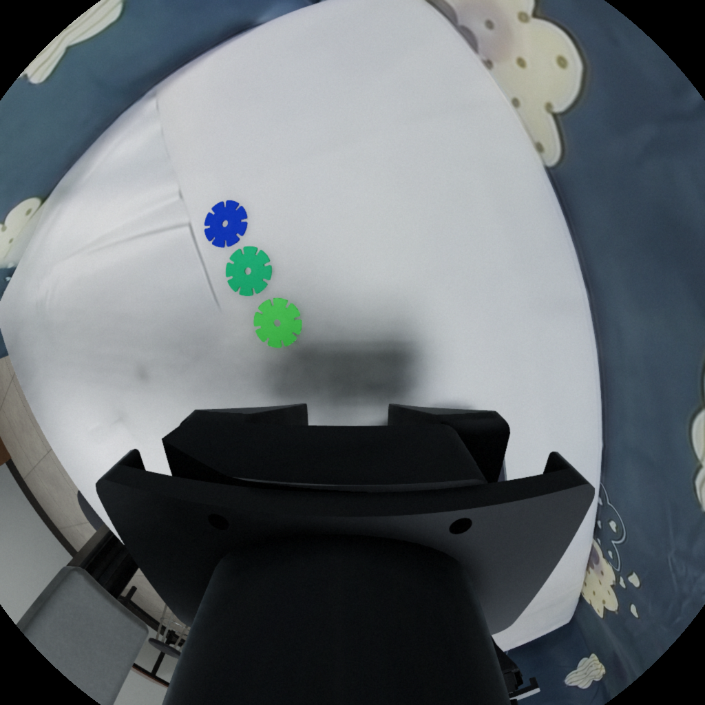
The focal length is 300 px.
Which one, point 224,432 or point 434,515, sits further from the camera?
point 224,432

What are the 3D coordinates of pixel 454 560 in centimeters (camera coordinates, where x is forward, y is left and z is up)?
(4.2, -1.8, -3.7)

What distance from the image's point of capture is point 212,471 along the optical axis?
0.179ft

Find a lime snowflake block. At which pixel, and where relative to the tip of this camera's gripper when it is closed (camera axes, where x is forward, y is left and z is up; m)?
[288, 321], offset (0.041, 0.038, 0.051)

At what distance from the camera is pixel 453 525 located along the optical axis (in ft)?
0.14

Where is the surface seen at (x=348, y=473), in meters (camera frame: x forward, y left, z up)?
(0.052, 0.001, -0.022)

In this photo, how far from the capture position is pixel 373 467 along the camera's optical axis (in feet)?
0.17

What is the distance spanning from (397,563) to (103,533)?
28.14 inches

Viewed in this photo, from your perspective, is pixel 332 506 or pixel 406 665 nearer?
pixel 406 665

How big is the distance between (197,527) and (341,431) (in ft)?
0.12

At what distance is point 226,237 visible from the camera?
0.17 m

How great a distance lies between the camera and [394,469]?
52mm

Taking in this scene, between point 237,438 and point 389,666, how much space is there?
5.4 centimetres

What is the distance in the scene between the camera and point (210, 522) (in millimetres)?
41

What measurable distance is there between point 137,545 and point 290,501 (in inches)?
1.69

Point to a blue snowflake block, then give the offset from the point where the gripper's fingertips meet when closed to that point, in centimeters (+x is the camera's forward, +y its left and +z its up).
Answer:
(214, 227), offset (2.7, 9.0, 11.5)

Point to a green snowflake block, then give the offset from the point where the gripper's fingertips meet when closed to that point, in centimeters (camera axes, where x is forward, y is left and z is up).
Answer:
[263, 270], offset (3.3, 5.4, 8.4)

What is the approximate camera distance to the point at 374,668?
0.02 meters

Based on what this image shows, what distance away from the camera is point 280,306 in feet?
0.61

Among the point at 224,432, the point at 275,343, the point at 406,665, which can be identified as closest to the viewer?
the point at 406,665
